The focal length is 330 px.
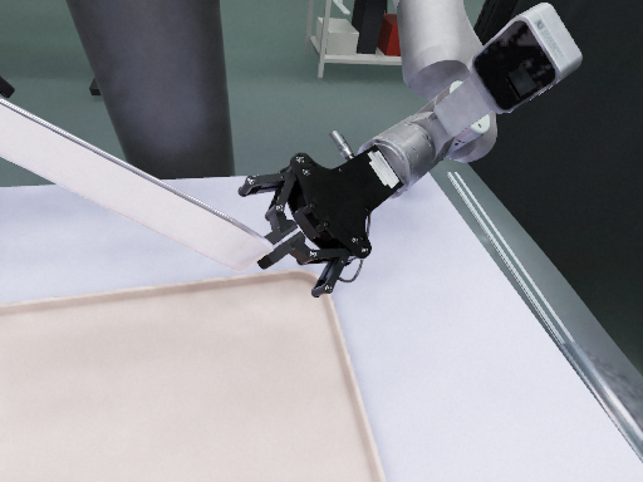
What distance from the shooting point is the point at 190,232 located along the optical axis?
13.9cm

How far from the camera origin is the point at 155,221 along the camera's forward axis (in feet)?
0.450

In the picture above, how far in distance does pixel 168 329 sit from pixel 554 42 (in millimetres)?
348

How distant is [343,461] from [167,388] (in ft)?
0.498

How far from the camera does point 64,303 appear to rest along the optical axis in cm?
30.4

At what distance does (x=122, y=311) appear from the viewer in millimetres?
313

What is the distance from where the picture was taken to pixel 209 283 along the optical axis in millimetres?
333

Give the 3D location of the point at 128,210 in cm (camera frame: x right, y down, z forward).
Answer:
(-7.8, -1.3, 13.5)

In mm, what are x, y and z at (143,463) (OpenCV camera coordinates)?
(-127, 159, 238)

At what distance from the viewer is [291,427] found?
0.265 m

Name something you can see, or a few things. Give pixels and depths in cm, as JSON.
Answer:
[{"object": "white dish", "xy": [183, 212], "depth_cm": 13.6}]

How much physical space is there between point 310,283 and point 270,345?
79 millimetres

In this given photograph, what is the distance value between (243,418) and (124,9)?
41.1 cm

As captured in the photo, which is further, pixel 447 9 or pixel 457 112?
pixel 447 9

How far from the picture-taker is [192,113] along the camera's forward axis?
44.3cm

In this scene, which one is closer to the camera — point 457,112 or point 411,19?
point 457,112

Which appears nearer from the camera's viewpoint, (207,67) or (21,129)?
(21,129)

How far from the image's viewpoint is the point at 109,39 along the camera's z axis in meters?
0.363
